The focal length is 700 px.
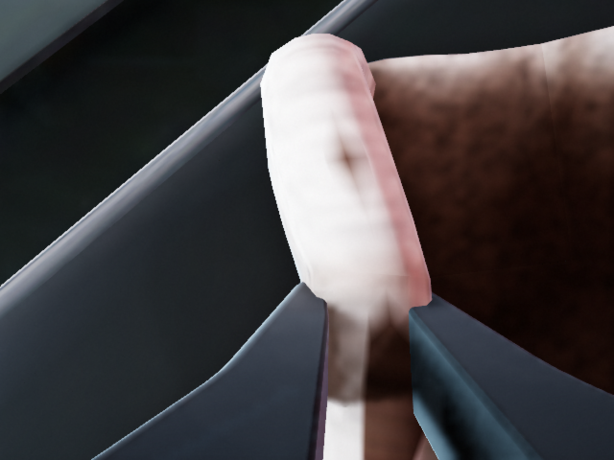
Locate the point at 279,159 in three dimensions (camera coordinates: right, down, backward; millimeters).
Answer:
(-3, -8, -75)

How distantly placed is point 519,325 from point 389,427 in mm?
31

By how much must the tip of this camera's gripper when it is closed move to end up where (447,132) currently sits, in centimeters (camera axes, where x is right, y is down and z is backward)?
(1.3, -2.5, -0.9)

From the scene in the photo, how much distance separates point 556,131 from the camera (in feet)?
0.30

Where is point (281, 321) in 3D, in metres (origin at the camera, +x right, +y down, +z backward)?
(-0.002, 0.008, -0.062)

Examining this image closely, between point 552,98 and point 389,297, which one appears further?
point 552,98

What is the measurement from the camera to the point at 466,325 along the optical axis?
0.199 feet

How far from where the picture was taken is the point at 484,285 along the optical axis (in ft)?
0.30

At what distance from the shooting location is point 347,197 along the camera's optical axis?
69mm

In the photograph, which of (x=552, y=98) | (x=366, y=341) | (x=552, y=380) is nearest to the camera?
(x=552, y=380)

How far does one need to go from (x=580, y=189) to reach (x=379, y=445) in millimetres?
46

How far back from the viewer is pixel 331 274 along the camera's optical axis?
0.07 m

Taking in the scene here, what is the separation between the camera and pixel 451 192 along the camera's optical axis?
94 mm

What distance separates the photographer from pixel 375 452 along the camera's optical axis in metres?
0.07

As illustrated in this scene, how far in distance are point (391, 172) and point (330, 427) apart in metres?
0.03

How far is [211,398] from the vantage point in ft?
0.14

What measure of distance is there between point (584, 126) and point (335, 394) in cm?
4.9

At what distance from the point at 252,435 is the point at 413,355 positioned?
0.03 m

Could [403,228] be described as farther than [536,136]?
No

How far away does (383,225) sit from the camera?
0.07m

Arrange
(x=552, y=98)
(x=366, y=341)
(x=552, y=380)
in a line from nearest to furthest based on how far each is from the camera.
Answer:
(x=552, y=380) < (x=366, y=341) < (x=552, y=98)

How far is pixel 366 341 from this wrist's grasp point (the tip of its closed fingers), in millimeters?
18

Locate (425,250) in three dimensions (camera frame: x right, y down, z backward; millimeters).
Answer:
(16, 3, -94)

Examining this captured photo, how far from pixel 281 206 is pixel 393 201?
1.6cm

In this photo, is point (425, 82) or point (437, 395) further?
point (425, 82)
